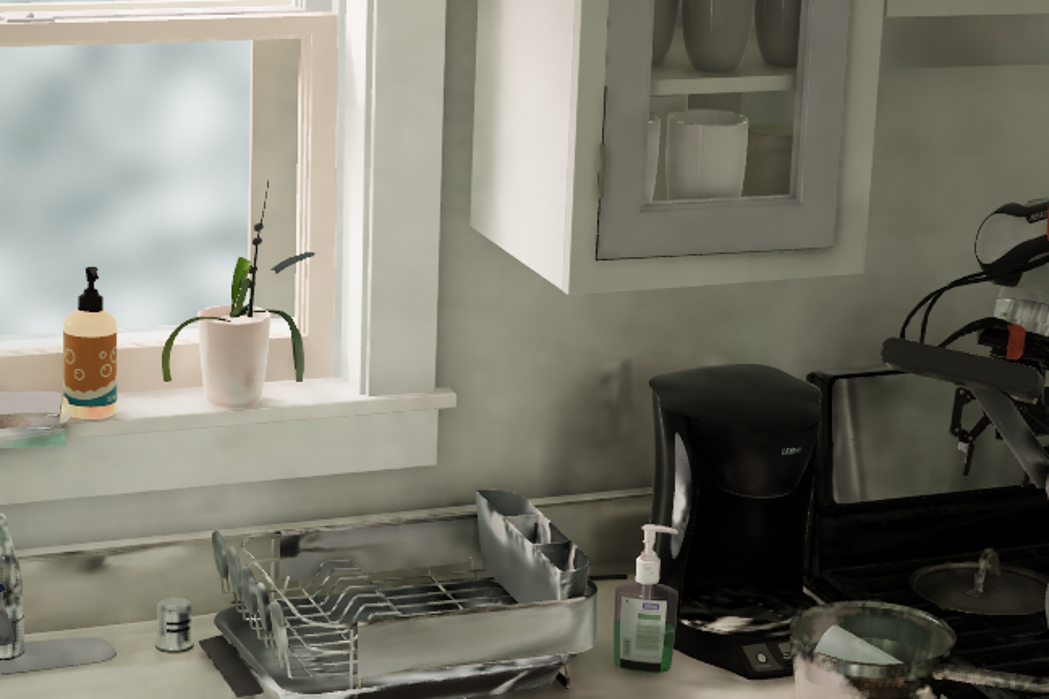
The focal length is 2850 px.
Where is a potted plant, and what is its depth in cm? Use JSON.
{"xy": [240, 342], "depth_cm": 341.7}
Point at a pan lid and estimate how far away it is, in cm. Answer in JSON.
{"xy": [1009, 584], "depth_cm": 360.9}
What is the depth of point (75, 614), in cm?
344.3
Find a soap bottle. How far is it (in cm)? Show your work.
Pixel: (97, 358)
Edge pixels: (90, 267), (90, 419)
Apparent span = 419 - 267 = 152 px
Real span: about 18.1 cm
Distance = focal length * real span / apparent span = 2850 * 18.1 / 152 = 339.4 cm
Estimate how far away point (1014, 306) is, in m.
3.503
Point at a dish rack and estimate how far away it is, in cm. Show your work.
Pixel: (431, 638)
Edge pixels: (235, 605), (597, 605)
Apparent span = 597 - 235 = 362 px
Real span: about 42.1 cm
Distance = focal length * real span / apparent span = 2850 * 42.1 / 362 = 331.5 cm
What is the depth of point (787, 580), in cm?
355.1
